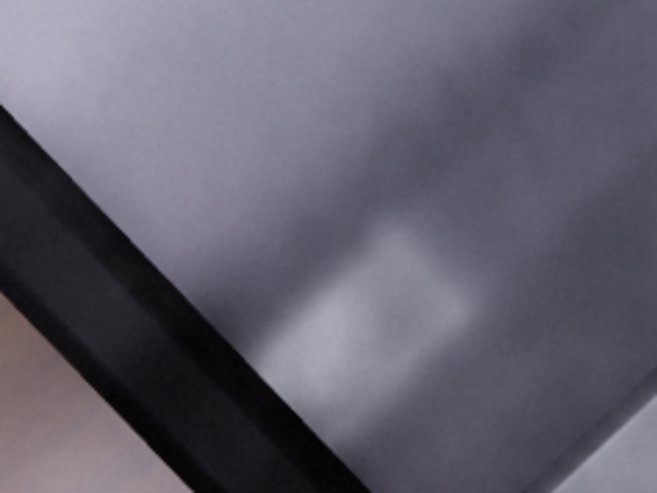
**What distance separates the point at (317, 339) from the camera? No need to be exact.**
The camera is 7 inches from the point at (317, 339).

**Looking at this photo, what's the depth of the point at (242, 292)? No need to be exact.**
Its depth is about 7 inches.

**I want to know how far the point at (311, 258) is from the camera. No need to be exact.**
Roughly 7 inches.

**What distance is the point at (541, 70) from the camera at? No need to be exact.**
Maybe 7 inches.

